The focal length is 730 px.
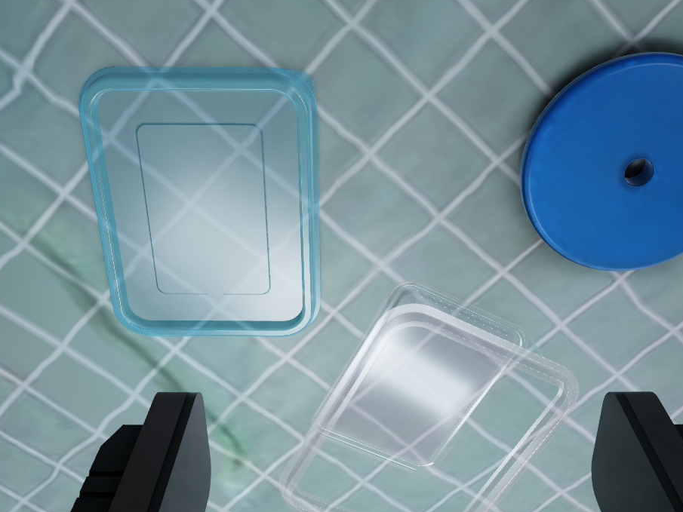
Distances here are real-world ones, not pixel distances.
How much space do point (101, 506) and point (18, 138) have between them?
28.9cm

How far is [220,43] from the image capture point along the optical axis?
327mm

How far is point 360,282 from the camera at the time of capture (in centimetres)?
38.5

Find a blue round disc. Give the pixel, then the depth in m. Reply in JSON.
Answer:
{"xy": [573, 151], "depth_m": 0.335}

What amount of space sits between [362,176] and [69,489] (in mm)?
275

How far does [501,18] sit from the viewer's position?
12.62 inches

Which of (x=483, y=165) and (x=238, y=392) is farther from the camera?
(x=238, y=392)

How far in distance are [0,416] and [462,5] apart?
0.341 metres

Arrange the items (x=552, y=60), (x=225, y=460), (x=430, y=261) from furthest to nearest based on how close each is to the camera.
1. (x=225, y=460)
2. (x=430, y=261)
3. (x=552, y=60)

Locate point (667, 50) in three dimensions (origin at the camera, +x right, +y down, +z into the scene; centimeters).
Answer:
(14.6, -9.3, 32.5)

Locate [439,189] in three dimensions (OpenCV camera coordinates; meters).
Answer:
(0.048, -0.033, 0.359)

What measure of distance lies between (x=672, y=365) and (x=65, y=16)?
0.359 metres

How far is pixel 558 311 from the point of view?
15.44 inches

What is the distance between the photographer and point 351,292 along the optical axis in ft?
1.272

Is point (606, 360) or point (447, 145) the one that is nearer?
point (447, 145)

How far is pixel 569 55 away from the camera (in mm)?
328

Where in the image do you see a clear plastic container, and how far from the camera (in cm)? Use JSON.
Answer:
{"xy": [490, 394], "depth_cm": 41.4}

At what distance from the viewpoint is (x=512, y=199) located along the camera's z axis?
36.1 centimetres

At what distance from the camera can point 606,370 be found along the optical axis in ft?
1.342
